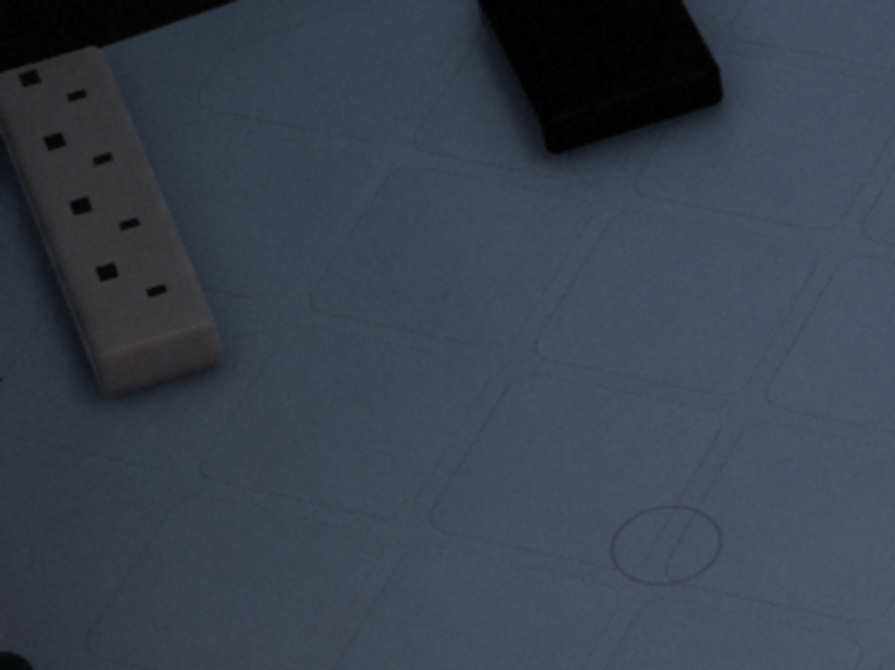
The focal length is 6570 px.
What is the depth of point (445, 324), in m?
2.702
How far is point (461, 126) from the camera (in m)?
2.791
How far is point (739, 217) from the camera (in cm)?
273.2
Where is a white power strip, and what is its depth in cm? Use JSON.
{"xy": [83, 183], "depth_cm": 274.8}
